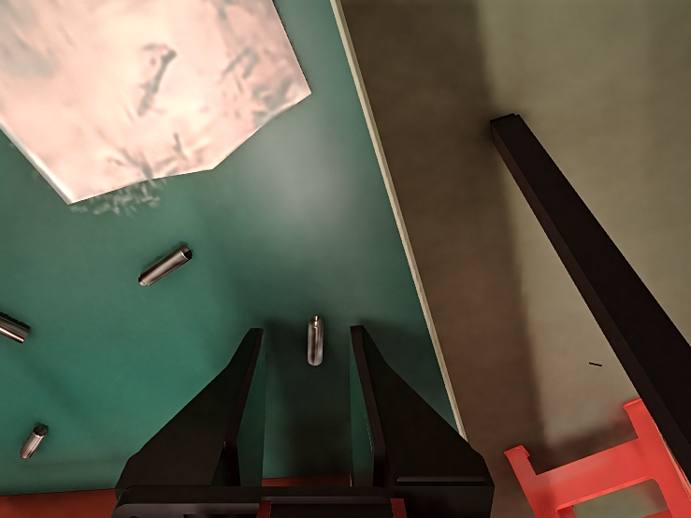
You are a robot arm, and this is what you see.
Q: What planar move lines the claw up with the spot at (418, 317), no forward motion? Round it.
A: I'd say 4 centimeters right and 1 centimeter up.
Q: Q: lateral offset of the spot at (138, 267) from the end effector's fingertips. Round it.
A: My estimate is 6 centimeters left.
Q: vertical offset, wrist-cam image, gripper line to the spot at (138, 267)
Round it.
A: That's 3 centimeters up, gripper frame.
